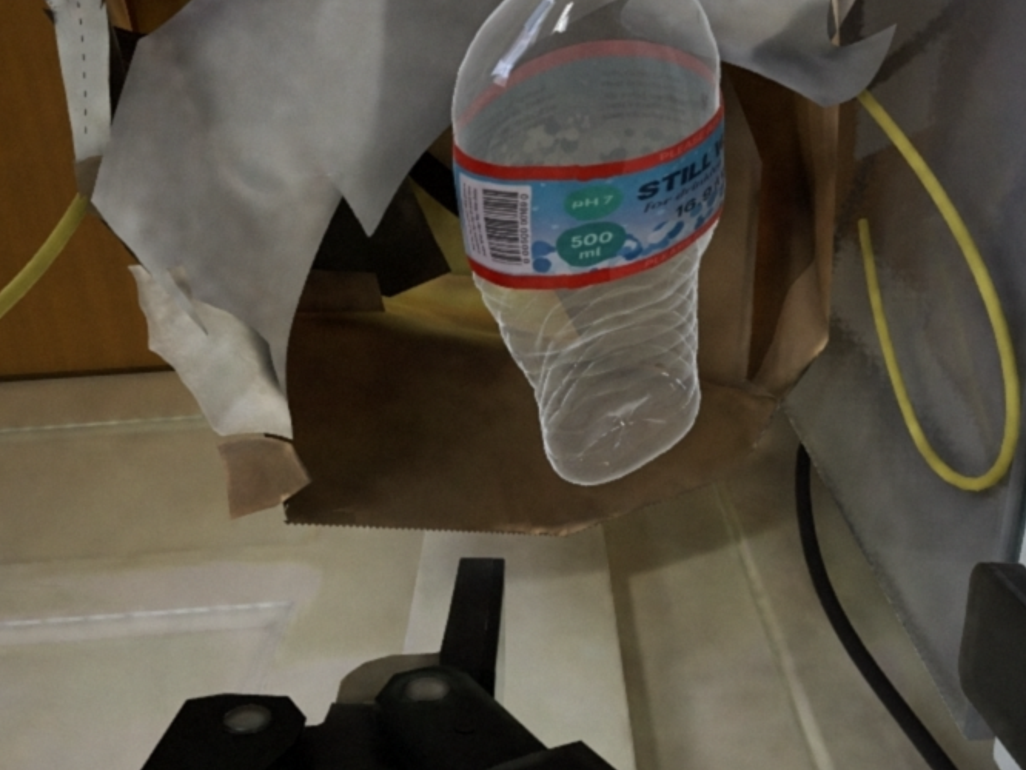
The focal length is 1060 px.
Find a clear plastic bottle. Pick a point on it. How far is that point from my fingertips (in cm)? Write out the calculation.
Where the fingertips would meet: pixel (725, 594), depth ≈ 17.2 cm
Clear plastic bottle: pixel (641, 148), depth ≈ 27.9 cm
Ahead = object depth − fingertip depth = 27.9 − 17.2 = 10.7 cm
Right of the fingertips ≈ -0.5 cm
Down from the fingertips ≈ -10.1 cm
Distance = √(ahead² + right² + down²) = √(10.7² + (-0.5)² + (-10.1)²) = 14.7 cm
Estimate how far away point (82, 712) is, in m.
0.634
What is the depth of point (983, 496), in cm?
30.3
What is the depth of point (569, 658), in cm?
41.2
